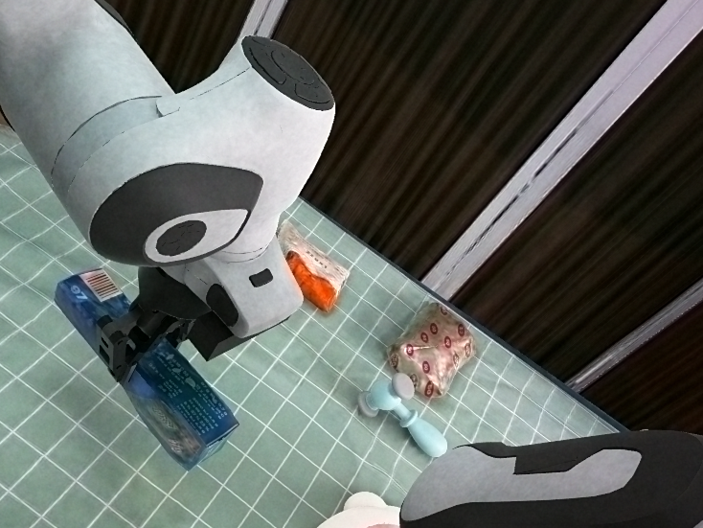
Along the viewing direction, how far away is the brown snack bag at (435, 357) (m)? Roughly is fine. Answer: About 0.99 meters.
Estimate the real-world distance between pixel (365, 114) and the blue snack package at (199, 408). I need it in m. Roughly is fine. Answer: About 0.70 meters.
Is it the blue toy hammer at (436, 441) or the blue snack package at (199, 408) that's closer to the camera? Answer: The blue snack package.
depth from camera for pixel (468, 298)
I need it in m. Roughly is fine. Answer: About 1.30 meters.
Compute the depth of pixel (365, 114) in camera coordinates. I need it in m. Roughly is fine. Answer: About 1.22 meters.
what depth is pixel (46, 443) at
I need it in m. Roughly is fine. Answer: About 0.71 meters.
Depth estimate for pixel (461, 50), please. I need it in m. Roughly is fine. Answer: About 1.10 meters.
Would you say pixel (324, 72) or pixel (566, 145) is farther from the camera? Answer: Pixel (324, 72).
